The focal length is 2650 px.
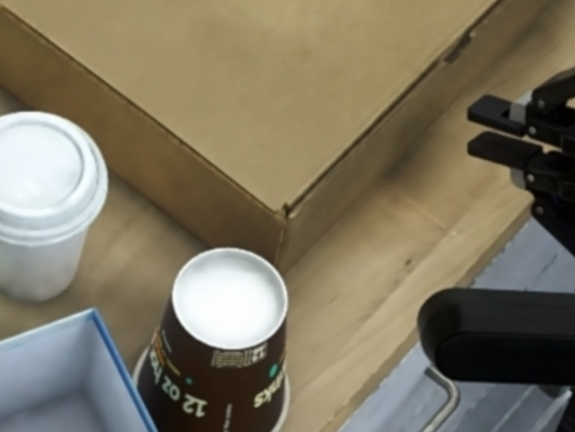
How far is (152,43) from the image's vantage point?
1.50 metres

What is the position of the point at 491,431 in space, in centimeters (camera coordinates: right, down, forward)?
(15.6, 16.5, 203.3)

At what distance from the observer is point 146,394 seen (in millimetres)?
1455

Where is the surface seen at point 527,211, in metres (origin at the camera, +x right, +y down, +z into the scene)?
(0.144, -0.002, 1.588)

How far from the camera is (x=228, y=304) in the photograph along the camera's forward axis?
1.40m

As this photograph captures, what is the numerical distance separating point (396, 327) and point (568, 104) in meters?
0.20

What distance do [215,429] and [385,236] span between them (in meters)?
0.18

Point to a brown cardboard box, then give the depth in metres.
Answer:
(196, 51), 1.502 metres

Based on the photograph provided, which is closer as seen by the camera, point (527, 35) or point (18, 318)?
point (18, 318)

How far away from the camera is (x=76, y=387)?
146.8 centimetres

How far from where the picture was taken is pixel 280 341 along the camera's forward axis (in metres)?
1.40

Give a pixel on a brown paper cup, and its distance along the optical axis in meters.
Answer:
[218,392], 1.409 meters

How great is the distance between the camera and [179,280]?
1.41 meters

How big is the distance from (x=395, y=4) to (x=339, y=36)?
41mm

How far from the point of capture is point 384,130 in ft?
4.92

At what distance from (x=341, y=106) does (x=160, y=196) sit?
120 millimetres

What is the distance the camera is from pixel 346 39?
1519 mm

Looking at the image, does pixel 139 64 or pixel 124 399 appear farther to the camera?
pixel 139 64
